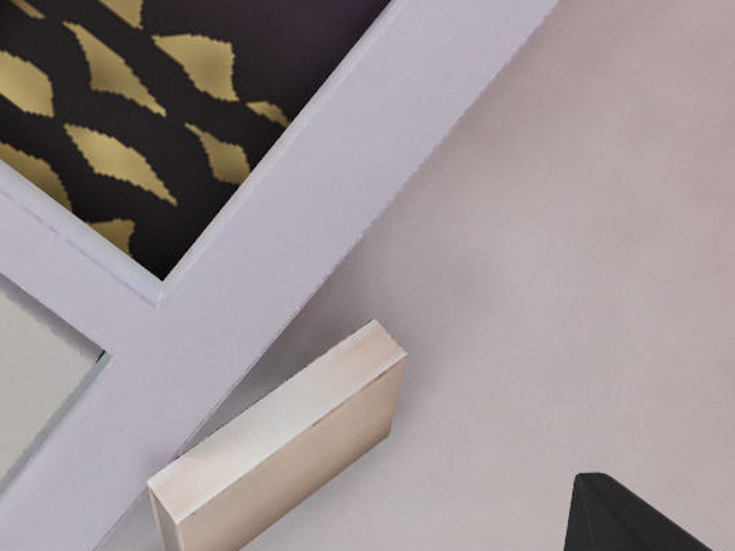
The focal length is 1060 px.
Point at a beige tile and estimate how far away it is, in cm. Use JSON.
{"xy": [224, 482], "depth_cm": 18.3}
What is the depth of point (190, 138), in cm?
18.8
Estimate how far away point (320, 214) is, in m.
0.176
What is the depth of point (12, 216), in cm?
17.8
